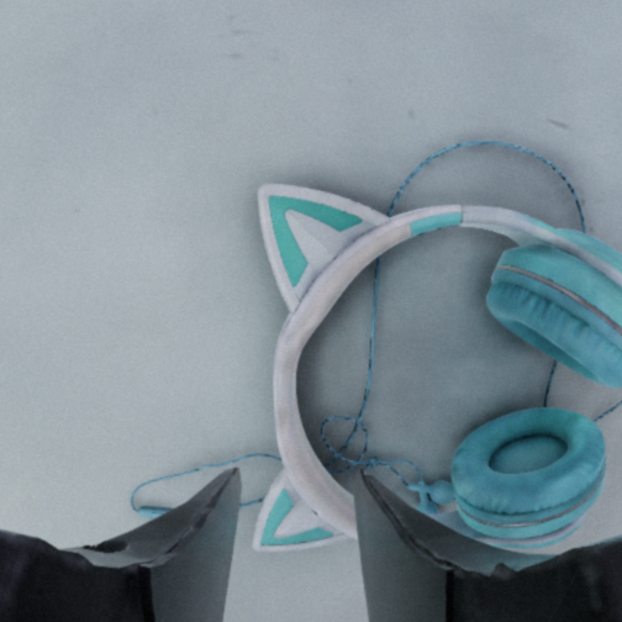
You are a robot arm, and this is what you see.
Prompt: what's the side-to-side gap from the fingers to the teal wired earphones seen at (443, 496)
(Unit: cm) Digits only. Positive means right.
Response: +8.5

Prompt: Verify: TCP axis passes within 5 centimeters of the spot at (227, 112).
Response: nope

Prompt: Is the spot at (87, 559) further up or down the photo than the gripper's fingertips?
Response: down

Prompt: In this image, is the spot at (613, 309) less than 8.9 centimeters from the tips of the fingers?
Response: nope

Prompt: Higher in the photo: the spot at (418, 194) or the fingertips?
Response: the spot at (418, 194)

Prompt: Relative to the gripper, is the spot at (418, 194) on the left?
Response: nope

